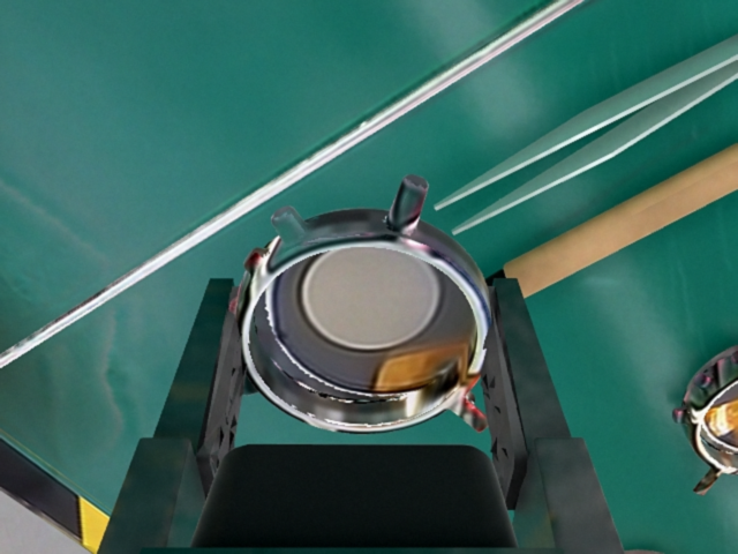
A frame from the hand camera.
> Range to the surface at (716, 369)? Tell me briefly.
The depth is 19.7cm.
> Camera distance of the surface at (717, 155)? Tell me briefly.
Looks like 16.3cm.
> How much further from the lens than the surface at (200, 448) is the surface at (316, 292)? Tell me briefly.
by 2.5cm
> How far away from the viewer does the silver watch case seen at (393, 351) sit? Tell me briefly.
It's about 14.1cm away.
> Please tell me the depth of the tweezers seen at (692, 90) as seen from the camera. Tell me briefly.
Maybe 15.3cm.
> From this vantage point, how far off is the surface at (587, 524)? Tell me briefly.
About 9.2cm from the camera.
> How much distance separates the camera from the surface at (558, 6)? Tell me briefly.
Approximately 14.5cm.
